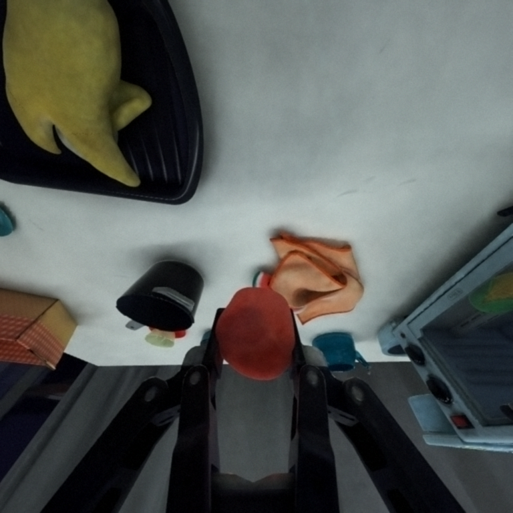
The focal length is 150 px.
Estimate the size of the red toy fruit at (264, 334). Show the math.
Real size ≈ 4.8 cm
Edges: (216, 323), (295, 341)
Size in pixels = √((295 − 216)² + (341 − 323)²) = 81 px
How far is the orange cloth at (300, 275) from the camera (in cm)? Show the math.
Real size ≈ 15.2 cm
Edges: (269, 284), (355, 260)
Size in pixels = √((355 − 269)² + (284 − 260)²) = 89 px
Distance from the camera = focal length × real size ÷ size in pixels = 150 × 15.2 ÷ 89 = 25.6 cm
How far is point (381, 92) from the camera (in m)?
0.142
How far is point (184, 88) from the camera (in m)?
0.121
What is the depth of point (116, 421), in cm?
6.1
